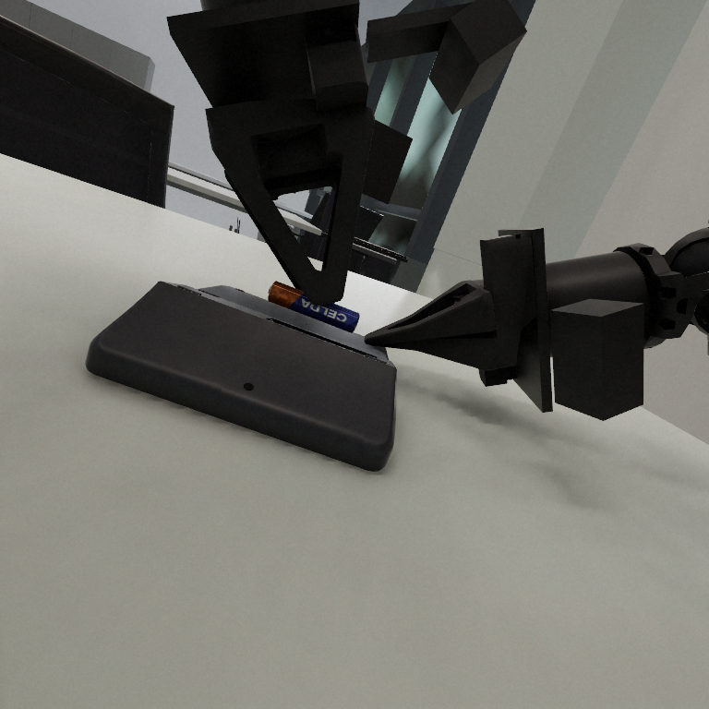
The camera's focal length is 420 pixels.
i need the depth for the point at (597,296)
Answer:
The point at (597,296) sits about 226 millimeters away.
What's the distance from my viewpoint to the dark grey calculator at (272,395)?
Answer:
About 155 millimeters.
the point at (622,400) or the point at (450,81) nearer to camera
Answer:
The point at (622,400) is closer.
i need the depth for the point at (512,310)
Answer:
Close to 229 millimeters.
Which is more close to camera, the point at (488,273) or the point at (608,350)?
Answer:
Should be the point at (608,350).
Let me know the depth of the point at (507,345).
Answer:
I'd estimate 233 millimeters.
